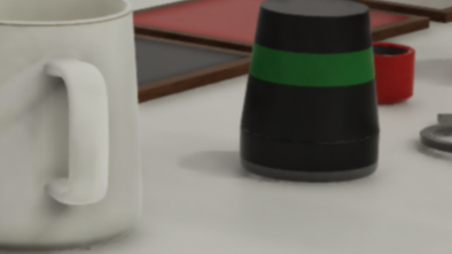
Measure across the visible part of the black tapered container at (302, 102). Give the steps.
Actual span ~ 5.6 cm
Edges: (246, 87), (376, 92)
Span in pixels = sqrt((376 - 246)**2 + (92 - 87)**2) = 130 px
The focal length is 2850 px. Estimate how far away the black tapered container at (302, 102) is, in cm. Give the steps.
Distance = focal length * actual span / span in pixels = 2850 * 5.6 / 130 = 122.8 cm
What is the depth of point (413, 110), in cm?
138.6
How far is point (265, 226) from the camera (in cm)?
115.7
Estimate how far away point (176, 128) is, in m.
1.32
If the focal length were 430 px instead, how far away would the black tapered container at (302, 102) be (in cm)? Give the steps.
Distance = focal length * actual span / span in pixels = 430 * 5.6 / 130 = 18.5 cm
